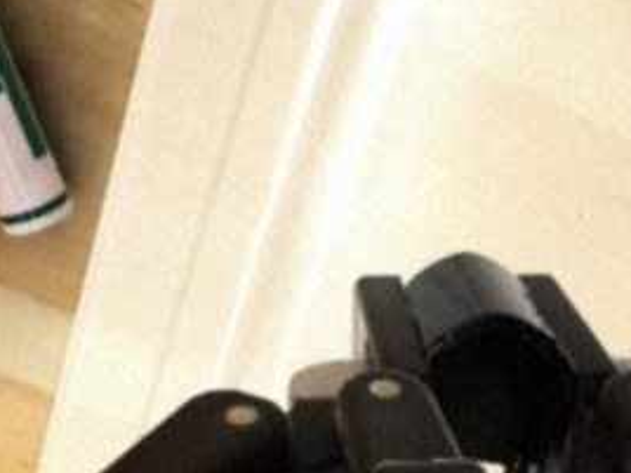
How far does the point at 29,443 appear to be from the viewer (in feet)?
0.901

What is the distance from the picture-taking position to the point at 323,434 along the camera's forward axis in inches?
4.81

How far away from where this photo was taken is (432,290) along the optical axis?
0.148 m

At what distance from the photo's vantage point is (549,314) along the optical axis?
14.9cm

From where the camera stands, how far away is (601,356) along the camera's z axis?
0.137 meters

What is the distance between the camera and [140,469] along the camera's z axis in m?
0.104

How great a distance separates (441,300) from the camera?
144 mm

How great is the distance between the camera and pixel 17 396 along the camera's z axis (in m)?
0.269

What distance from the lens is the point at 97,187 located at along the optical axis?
0.816 feet
